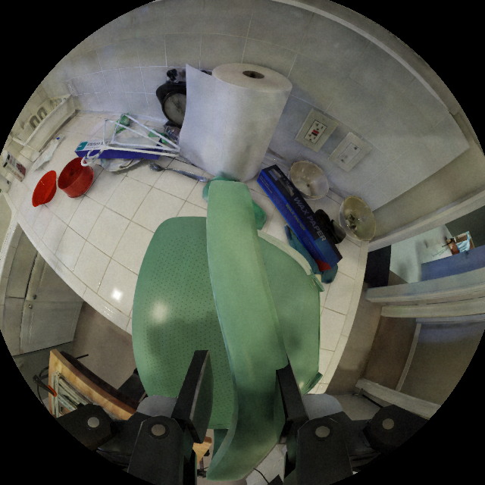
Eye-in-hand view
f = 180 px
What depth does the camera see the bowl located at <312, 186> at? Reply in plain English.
The distance between the camera and the bowl located at <312, 186> comes out to 500 millimetres.

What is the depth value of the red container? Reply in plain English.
The red container appears at a camera distance of 367 millimetres.

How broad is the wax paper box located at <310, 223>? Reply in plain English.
The width across the wax paper box located at <310, 223> works out to 73 millimetres.

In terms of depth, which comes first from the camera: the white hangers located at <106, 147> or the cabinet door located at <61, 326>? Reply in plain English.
In the comparison between the white hangers located at <106, 147> and the cabinet door located at <61, 326>, the closer to the camera is the white hangers.

